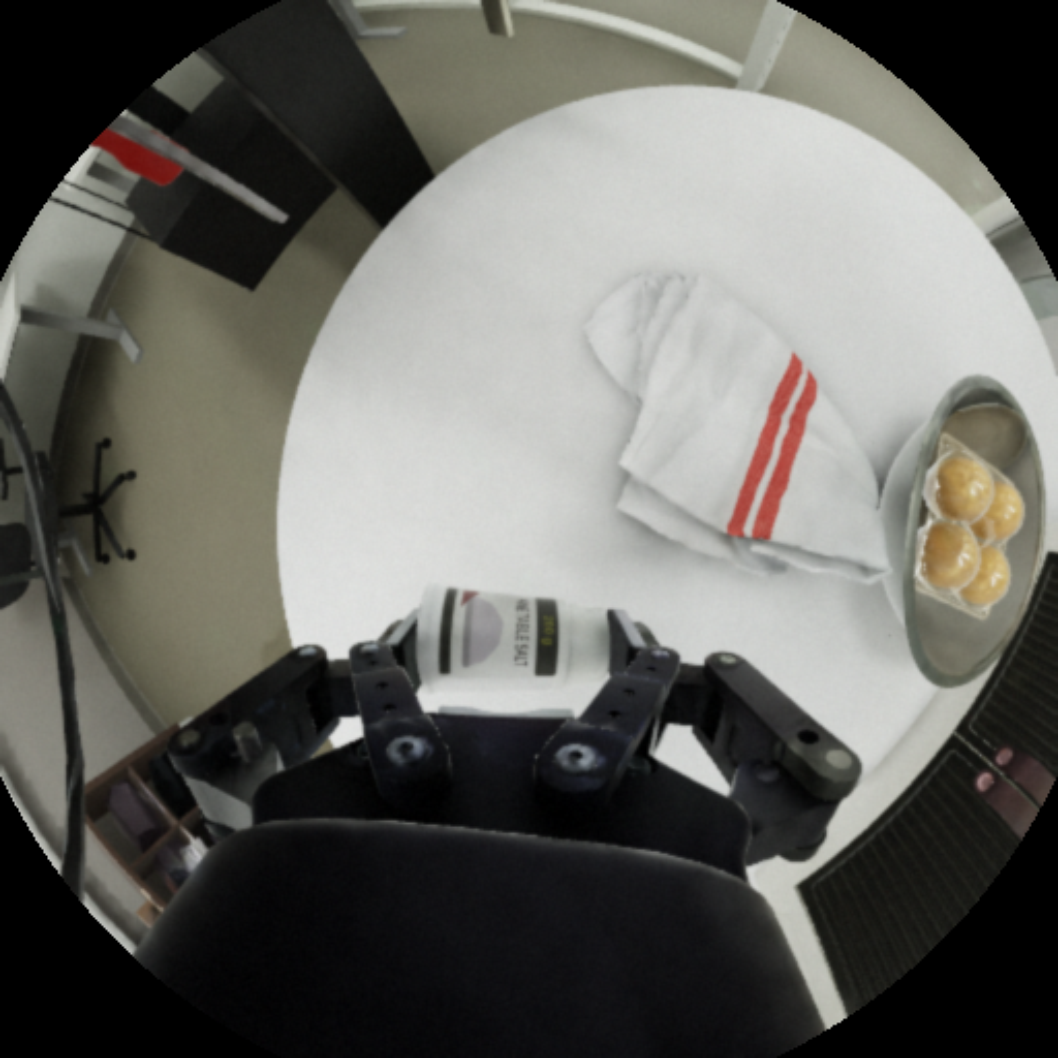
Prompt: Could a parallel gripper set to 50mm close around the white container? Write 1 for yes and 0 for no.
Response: 1

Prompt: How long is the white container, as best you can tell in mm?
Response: 68

